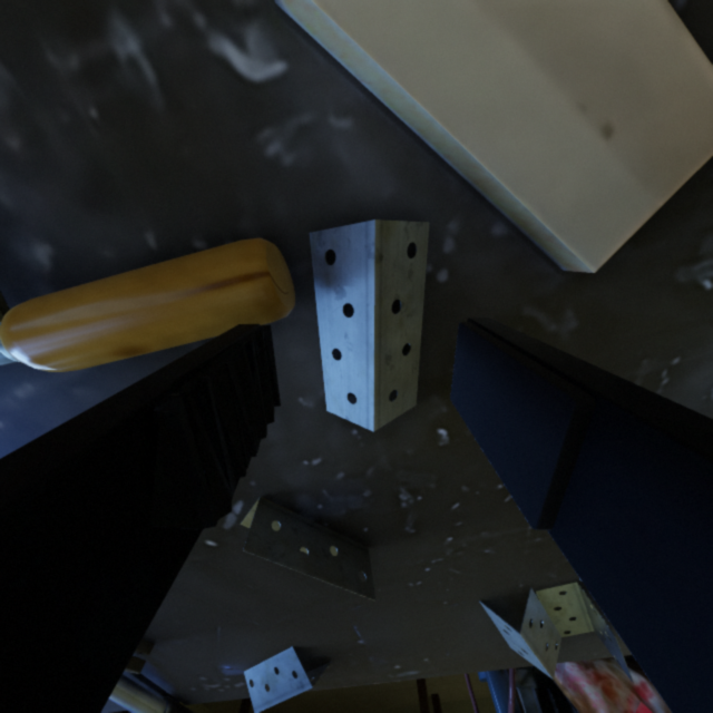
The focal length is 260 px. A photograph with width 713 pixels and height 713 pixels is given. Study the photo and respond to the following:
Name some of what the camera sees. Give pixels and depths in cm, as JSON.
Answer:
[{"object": "metal angle bracket", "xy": [379, 260], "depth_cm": 9.0}]

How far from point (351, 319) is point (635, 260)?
0.386 ft

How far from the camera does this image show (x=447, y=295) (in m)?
0.113

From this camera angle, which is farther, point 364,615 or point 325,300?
point 364,615

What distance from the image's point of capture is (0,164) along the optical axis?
9.7 centimetres

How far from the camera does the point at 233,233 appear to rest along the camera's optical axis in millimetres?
105

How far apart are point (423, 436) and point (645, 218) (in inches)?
4.73

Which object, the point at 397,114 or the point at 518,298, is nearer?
the point at 397,114

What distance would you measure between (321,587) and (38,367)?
0.724 feet

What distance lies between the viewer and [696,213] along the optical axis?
100 millimetres

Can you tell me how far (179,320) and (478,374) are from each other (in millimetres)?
94

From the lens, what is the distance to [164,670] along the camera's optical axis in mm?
260

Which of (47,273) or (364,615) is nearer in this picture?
(47,273)

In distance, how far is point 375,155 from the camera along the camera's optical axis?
94 mm

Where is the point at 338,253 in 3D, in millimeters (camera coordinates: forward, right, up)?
(98, -7, 38)

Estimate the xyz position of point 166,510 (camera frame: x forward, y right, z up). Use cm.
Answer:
(4.0, -2.9, -2.3)

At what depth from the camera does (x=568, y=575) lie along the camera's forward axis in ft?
0.621

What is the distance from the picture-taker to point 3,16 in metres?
0.082
